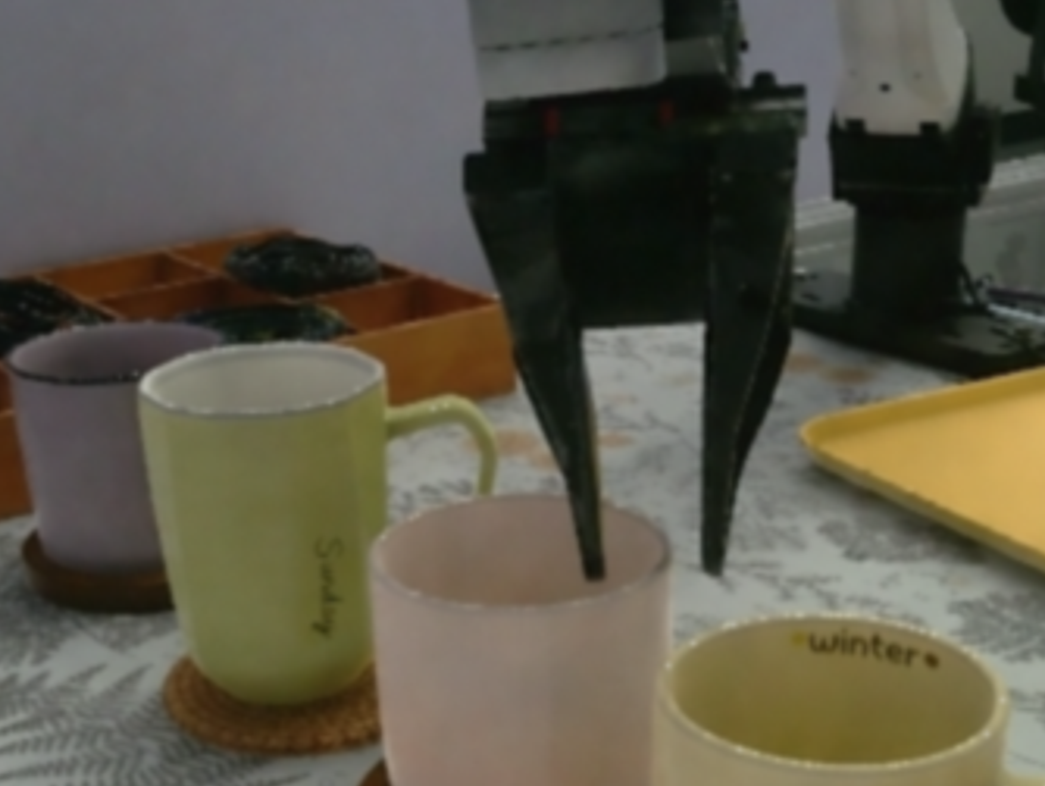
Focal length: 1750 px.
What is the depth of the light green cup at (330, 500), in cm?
63.2
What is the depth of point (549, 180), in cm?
43.0
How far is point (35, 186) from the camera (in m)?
1.035
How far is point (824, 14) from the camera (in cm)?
133.5
